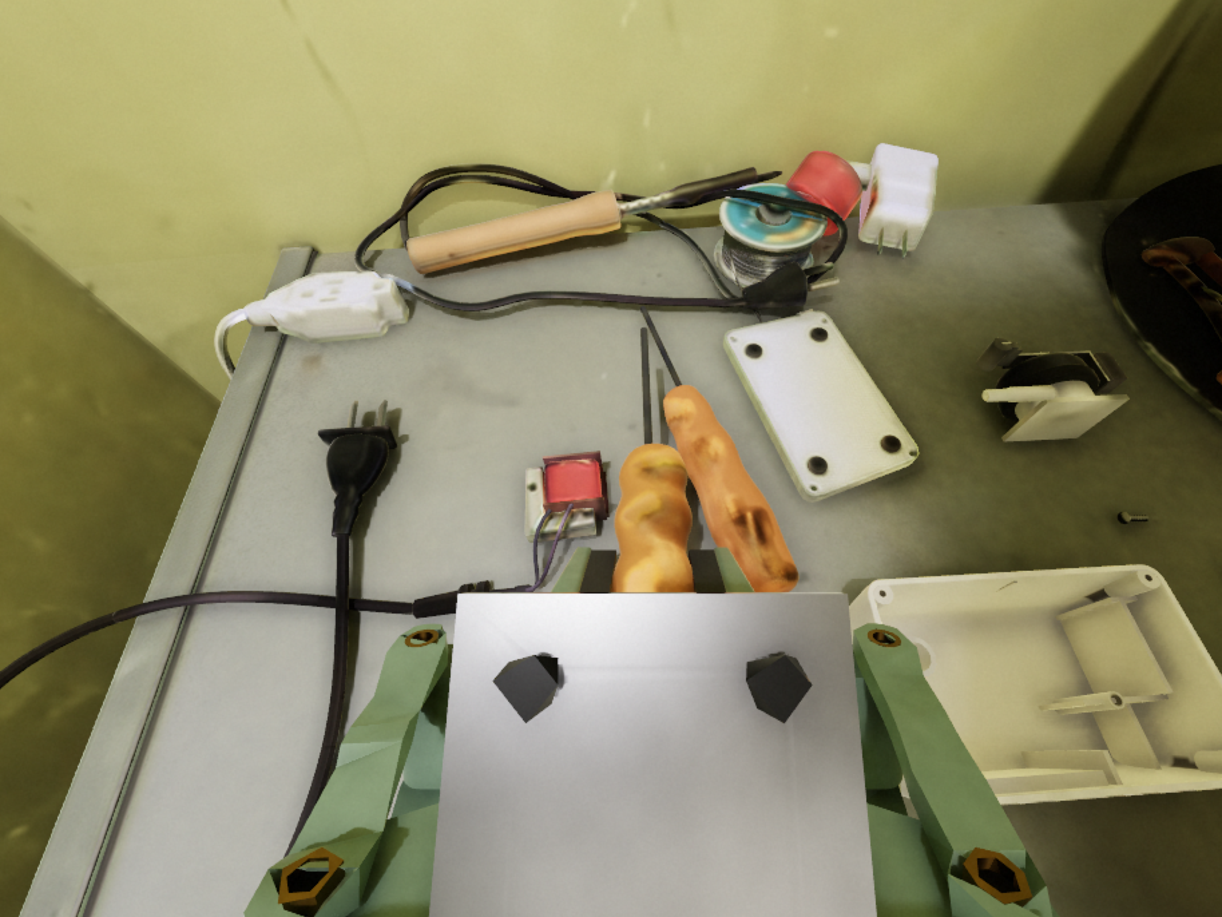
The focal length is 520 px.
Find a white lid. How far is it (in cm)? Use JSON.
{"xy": [826, 416], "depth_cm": 23.1}
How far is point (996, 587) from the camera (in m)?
0.164
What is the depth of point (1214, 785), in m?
0.129
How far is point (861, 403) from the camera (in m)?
0.235
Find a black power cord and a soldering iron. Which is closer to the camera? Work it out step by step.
Black power cord: pixel (349, 452), depth ≈ 20.6 cm
Soldering iron: pixel (539, 225), depth ≈ 27.9 cm
Comparison: 20.6 < 27.9
Answer: black power cord
